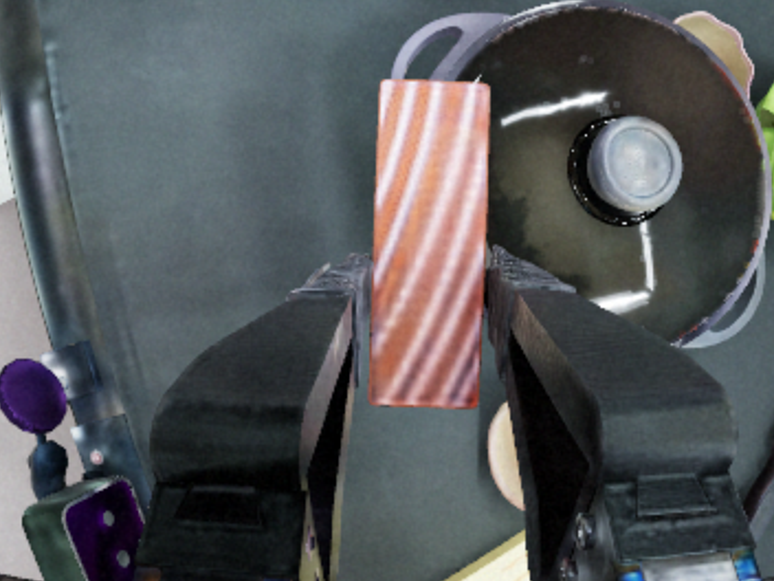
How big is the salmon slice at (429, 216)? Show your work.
Real size ≈ 7.5 cm
Opposite edges: (423, 406), (434, 81)
Size in the image = √((434 − 423)² + (406 − 81)²) = 325 px
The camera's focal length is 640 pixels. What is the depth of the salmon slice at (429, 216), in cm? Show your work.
Distance = focal length × real size / size in the image = 640 × 7.5 / 325 = 14.8 cm
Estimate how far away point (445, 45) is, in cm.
24.2
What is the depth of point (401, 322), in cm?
14.3
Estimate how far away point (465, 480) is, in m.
0.252
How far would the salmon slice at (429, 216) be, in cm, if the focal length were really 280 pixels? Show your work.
Distance = focal length × real size / size in the image = 280 × 7.5 / 325 = 6.5 cm
